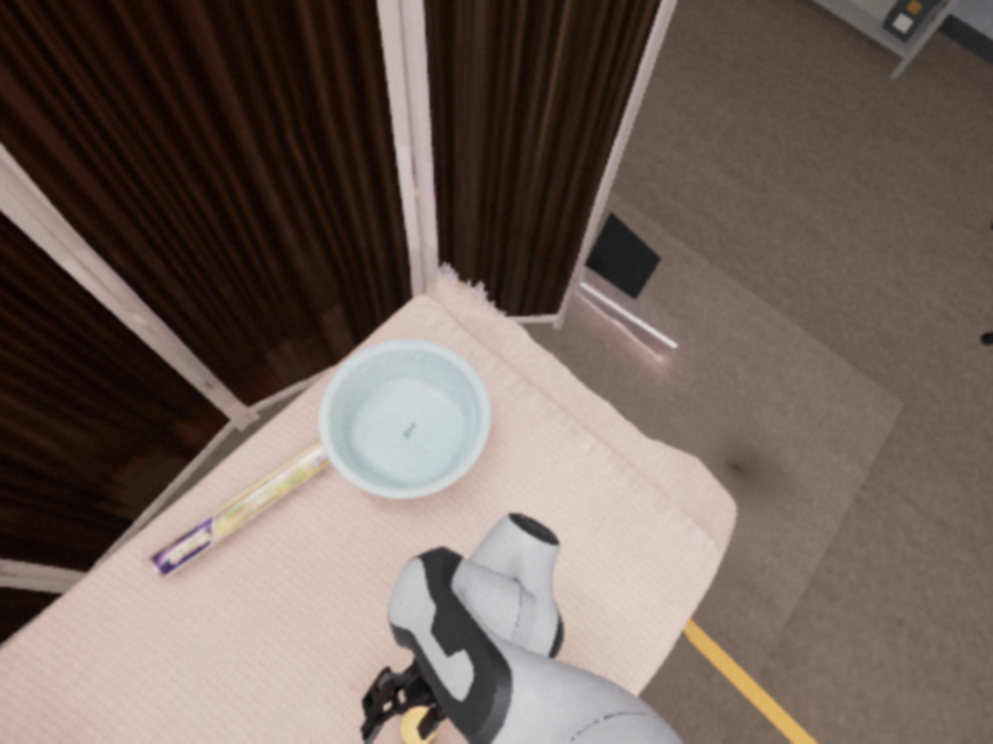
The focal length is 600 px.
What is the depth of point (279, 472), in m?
0.920
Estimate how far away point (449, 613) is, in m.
0.513
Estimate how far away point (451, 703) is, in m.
0.449
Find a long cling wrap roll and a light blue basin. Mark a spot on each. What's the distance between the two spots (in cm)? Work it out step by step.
Long cling wrap roll: pixel (181, 554), depth ≈ 86.0 cm
Light blue basin: pixel (373, 428), depth ≈ 100.1 cm
Offset in the image plane ≈ 28.5 cm
Depth offset = 100.1 - 86.0 = 14.1 cm
Straight-line distance = √(offset in the image plane² + depth offset²) = √(28.5² + 14.1²) = 31.8 cm
